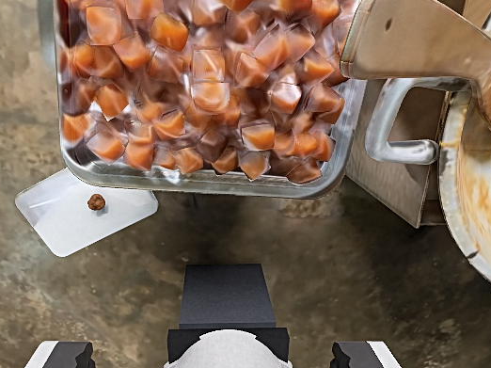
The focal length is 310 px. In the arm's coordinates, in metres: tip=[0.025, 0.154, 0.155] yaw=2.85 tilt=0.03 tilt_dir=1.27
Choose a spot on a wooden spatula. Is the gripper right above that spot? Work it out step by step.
Wooden spatula: at (413, 38)
Spot straight below the gripper: (211, 171)
Offset right in the picture ≈ 0.096 m
Offset up in the picture ≈ 0.104 m
Picture right, in the arm's axes = (cos(yaw), sin(yaw)) = (cos(2.85), sin(2.85)) = (-0.958, 0.287)
Picture up, in the arm's axes = (-sin(yaw), cos(yaw)) = (-0.287, -0.958)
Move = offset right * picture right + offset up * picture up = 0.096 * (-0.958, 0.287) + 0.104 * (-0.287, -0.958) = (-0.122, -0.072) m
New position = tip + move = (0.025, 0.154) + (-0.122, -0.072) = (-0.097, 0.082) m
Distance to move = sqrt((-0.122)^2 + (-0.072)^2) = 0.142 m
Lined up (within 0.02 m)? 0.142 >= 0.02, so no
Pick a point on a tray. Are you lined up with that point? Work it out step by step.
Tray: at (233, 185)
Spot straight below the gripper: (211, 171)
Offset right in the picture ≈ 0.021 m
Offset up in the picture ≈ -0.009 m
Picture right, in the arm's axes = (cos(yaw), sin(yaw)) = (cos(2.85), sin(2.85)) = (-0.958, 0.287)
Picture up, in the arm's axes = (-sin(yaw), cos(yaw)) = (-0.287, -0.958)
Move = offset right * picture right + offset up * picture up = 0.021 * (-0.958, 0.287) + (-0.009) * (-0.287, -0.958) = (-0.018, 0.015) m
New position = tip + move = (0.025, 0.154) + (-0.018, 0.015) = (0.007, 0.169) m
Distance to move = sqrt((-0.018)^2 + 0.015^2) = 0.023 m
Lined up (within 0.02 m)? 0.023 >= 0.02, so no
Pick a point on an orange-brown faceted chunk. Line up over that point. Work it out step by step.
Orange-brown faceted chunk: at (259, 164)
Spot straight below the gripper: (211, 171)
Offset right in the picture ≈ 0.042 m
Offset up in the picture ≈ 0.012 m
Picture right, in the arm's axes = (cos(yaw), sin(yaw)) = (cos(2.85), sin(2.85)) = (-0.958, 0.287)
Picture up, in the arm's axes = (-sin(yaw), cos(yaw)) = (-0.287, -0.958)
Move = offset right * picture right + offset up * picture up = 0.042 * (-0.958, 0.287) + 0.012 * (-0.287, -0.958) = (-0.044, 0.001) m
New position = tip + move = (0.025, 0.154) + (-0.044, 0.001) = (-0.019, 0.155) m
Distance to move = sqrt((-0.044)^2 + 0.001^2) = 0.044 m
Lined up before moving (within 0.02 m)? 0.044 >= 0.02, so no
